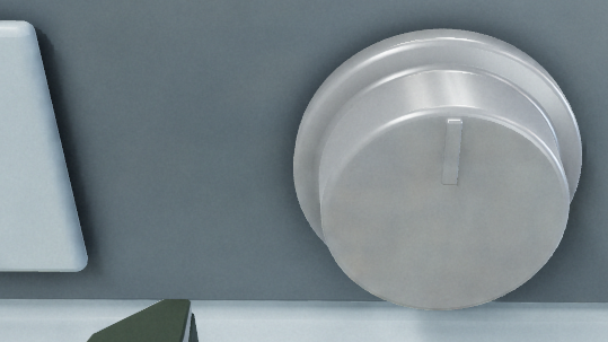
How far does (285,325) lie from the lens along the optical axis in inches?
5.81

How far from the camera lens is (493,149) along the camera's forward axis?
0.331ft

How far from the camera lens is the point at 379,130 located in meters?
0.10

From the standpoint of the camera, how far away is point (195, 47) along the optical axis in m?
0.12

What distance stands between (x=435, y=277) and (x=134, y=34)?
6.3cm

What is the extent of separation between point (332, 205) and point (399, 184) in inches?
0.43

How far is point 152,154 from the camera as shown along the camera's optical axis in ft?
0.42

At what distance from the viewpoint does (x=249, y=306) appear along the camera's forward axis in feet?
0.49

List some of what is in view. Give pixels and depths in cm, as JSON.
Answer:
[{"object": "washing machine dial", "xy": [487, 187], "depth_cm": 10.4}]

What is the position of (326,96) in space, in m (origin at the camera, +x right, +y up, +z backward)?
(0.004, 0.012, -0.112)

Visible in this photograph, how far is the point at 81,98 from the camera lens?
0.12 metres

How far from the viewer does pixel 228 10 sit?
0.368 feet

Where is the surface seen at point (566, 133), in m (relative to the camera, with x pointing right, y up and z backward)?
(0.043, 0.006, -0.112)
